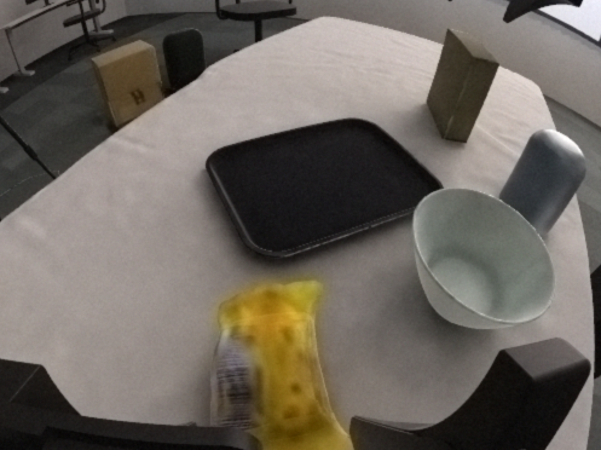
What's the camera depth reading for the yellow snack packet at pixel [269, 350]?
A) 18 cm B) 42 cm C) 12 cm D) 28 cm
A
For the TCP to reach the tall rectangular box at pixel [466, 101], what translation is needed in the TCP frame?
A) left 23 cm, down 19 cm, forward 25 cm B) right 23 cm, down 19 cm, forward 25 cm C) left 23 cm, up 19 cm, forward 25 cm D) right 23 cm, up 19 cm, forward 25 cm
D
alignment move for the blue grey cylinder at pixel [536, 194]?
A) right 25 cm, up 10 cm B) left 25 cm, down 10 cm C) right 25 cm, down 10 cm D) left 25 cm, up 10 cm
A
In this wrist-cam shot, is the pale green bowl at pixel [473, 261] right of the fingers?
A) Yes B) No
A
